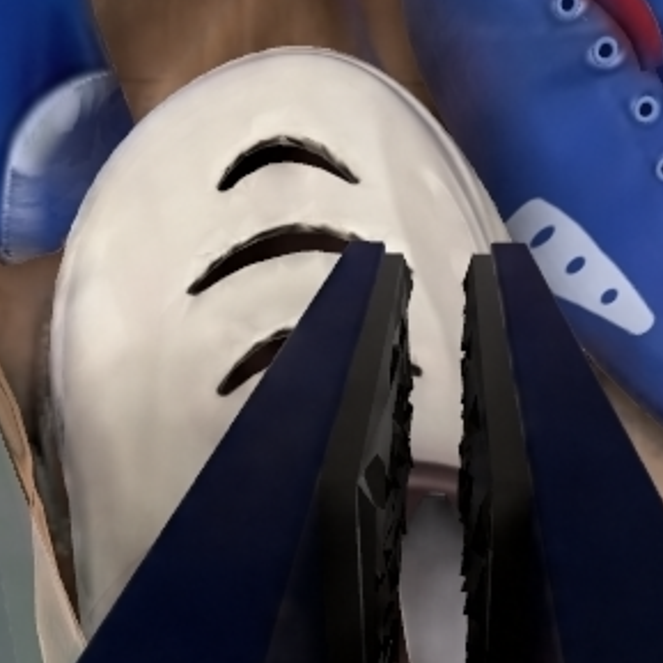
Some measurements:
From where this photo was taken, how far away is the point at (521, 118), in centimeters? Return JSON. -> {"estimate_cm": 22.6}
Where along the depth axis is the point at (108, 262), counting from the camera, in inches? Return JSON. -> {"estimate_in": 7.8}
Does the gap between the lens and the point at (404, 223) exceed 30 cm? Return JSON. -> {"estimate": false}
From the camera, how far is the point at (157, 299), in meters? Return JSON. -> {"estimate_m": 0.185}
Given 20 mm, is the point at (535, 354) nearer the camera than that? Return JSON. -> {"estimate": false}
